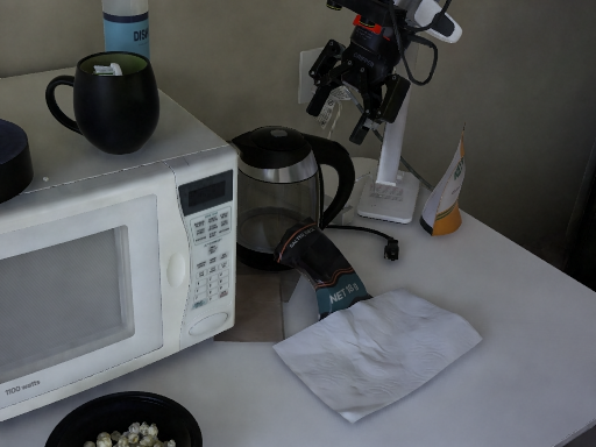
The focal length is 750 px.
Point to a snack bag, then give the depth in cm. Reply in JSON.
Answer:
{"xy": [321, 264], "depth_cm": 118.0}

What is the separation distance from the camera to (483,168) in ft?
6.641

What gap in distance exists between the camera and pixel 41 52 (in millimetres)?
1173

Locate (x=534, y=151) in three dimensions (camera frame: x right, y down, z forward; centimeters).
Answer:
(67.3, -20.4, 213.5)

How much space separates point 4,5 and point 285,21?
51.8 centimetres

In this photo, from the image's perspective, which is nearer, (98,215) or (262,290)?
(98,215)

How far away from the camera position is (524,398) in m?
1.063

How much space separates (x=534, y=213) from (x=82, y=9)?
61.93 inches

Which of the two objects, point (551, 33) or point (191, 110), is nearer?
point (191, 110)

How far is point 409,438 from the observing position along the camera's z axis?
0.988m

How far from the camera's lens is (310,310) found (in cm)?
120.4

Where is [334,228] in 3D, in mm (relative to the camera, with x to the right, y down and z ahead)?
(69, 10, 1417)

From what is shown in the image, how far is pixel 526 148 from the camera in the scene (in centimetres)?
210.2

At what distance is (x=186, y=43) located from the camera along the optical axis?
1.316 metres

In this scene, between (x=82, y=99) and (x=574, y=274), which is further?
(x=574, y=274)

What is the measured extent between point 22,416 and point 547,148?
1670 millimetres

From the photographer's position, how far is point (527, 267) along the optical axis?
134.6 centimetres

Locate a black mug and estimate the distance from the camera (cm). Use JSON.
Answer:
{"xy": [125, 103], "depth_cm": 89.5}

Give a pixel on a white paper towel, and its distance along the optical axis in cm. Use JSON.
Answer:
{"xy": [373, 353], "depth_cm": 111.8}

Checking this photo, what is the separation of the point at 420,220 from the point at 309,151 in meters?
0.331
